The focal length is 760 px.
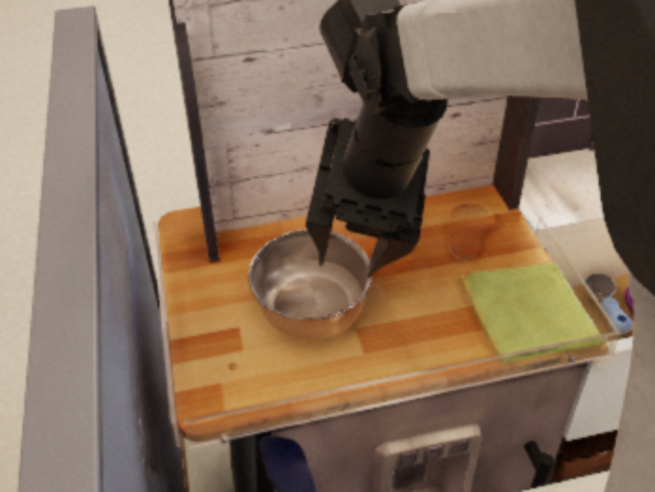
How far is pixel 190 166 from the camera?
176.4cm

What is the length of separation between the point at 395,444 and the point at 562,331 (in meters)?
0.190

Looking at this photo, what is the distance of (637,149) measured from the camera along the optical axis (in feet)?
0.850

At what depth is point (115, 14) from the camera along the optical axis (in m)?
2.318

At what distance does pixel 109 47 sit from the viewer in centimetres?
216.7

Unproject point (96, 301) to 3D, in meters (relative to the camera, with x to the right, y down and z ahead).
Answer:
(-0.159, 0.037, 0.524)

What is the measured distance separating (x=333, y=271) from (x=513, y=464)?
289 millimetres

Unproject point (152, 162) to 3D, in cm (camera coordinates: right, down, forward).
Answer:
(-41.3, -19.8, 177.6)

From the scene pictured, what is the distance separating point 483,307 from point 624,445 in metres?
0.373

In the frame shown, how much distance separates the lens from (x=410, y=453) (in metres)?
0.738

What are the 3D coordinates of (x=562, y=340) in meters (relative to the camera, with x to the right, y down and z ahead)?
(0.214, 0.086, 0.706)

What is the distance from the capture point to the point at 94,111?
0.690m

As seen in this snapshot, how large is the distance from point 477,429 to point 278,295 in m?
0.232

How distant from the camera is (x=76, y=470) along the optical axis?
0.434 metres

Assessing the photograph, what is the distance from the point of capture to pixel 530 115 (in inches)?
30.03

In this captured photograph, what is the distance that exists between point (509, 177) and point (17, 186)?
4.165ft

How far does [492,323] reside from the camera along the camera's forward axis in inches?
28.20
